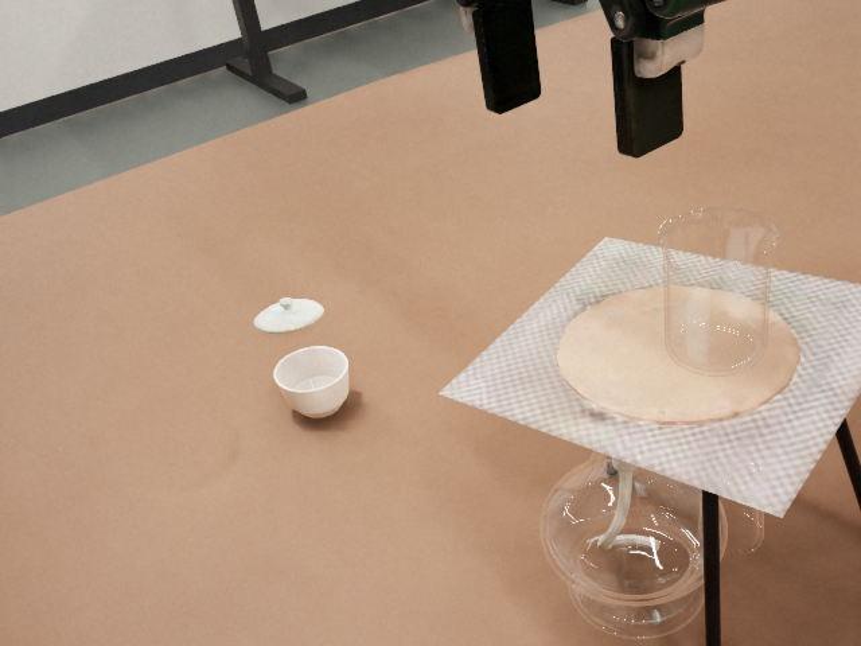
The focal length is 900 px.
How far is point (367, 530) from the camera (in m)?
0.44
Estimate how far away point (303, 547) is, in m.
0.44
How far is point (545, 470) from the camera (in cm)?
45.8
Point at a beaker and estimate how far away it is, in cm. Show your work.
Position in the image: (725, 238)
Endpoints: (718, 206), (718, 376)
Size in the image = 376 - 206 = 170 px
Actual size: about 5.8 cm
Depth = focal length * actual size / size in the image = 900 * 5.8 / 170 = 30.7 cm
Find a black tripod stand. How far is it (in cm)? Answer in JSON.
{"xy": [710, 586], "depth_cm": 31.7}
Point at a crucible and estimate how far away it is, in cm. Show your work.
Position in the image: (320, 377)
Endpoints: (276, 382), (348, 382)
Size in the image = 348 - 276 = 72 px
Actual size: about 4.1 cm
Depth = focal length * actual size / size in the image = 900 * 4.1 / 72 = 51.2 cm
